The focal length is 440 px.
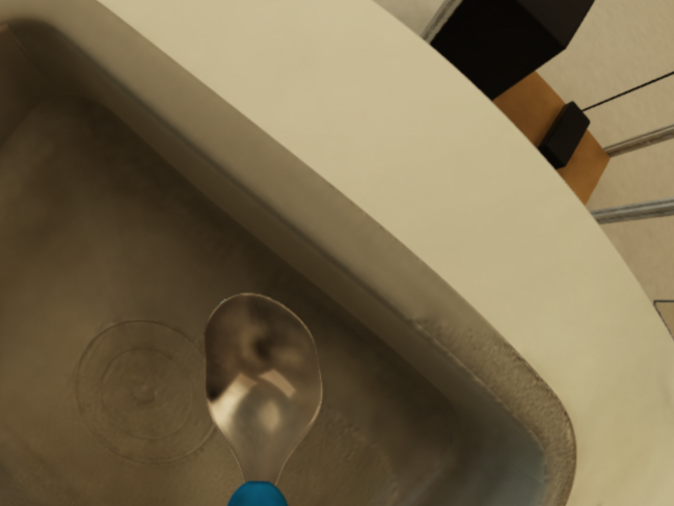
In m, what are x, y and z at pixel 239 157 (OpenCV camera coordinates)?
(-0.021, -0.021, 0.092)

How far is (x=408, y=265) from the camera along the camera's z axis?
9.8 centimetres

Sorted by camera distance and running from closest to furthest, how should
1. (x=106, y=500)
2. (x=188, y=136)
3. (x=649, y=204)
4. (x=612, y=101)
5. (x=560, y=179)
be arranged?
(x=188, y=136) < (x=560, y=179) < (x=106, y=500) < (x=649, y=204) < (x=612, y=101)

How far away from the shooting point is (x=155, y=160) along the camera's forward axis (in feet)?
0.50

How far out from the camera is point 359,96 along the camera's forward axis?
0.10m

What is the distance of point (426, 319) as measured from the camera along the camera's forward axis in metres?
0.10

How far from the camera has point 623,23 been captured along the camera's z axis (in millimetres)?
968

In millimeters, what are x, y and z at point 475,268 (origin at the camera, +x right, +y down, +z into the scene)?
(35, 4, 106)

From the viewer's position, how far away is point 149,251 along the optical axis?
15.5 cm

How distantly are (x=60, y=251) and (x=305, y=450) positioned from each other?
128 millimetres

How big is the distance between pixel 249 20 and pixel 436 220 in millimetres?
68

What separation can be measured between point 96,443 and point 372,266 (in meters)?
0.14

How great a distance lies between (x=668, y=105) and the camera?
38.76 inches

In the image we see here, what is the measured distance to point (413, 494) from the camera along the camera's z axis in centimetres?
16.5

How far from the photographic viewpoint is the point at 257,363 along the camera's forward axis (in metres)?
0.11

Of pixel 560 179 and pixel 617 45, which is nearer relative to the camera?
pixel 560 179

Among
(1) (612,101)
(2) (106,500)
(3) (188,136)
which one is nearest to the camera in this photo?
(3) (188,136)

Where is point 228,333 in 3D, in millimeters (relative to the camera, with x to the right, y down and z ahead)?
(-26, 20, 103)

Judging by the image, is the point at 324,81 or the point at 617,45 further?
the point at 617,45

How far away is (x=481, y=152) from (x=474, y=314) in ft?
0.14

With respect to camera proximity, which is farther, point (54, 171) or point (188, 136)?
point (54, 171)

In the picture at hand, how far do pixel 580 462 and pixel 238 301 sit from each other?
116 mm

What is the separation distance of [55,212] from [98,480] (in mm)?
116
